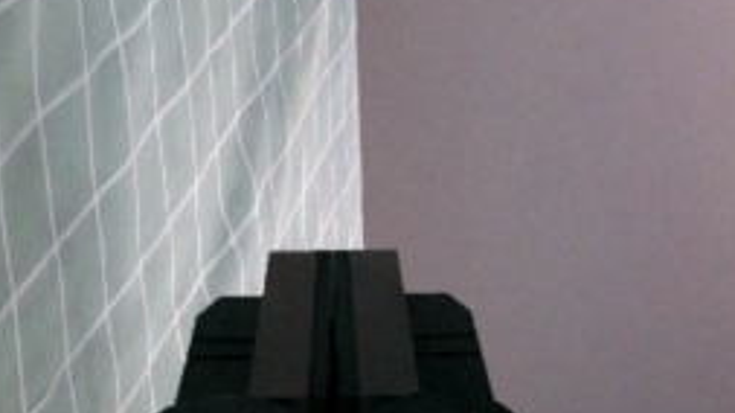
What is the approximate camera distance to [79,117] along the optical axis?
0.54 meters

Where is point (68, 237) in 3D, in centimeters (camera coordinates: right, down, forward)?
(-10.7, 1.1, 53.7)

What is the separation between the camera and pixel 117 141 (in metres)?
0.58

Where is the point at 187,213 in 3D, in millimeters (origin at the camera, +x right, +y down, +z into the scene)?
(-81, 3, 677)

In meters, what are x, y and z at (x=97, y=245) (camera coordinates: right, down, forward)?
(-0.102, 0.015, 0.566)

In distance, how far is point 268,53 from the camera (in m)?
0.81

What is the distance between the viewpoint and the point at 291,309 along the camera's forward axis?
0.14 meters

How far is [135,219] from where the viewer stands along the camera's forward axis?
1.983 ft

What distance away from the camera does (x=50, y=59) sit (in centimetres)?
51.1

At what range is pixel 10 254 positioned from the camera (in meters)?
0.49

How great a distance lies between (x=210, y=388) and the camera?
0.445ft

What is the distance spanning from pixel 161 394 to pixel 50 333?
0.14 meters

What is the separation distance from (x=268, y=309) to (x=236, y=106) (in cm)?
61.9

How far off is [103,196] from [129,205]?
0.03 meters

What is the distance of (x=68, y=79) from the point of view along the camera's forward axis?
526 mm
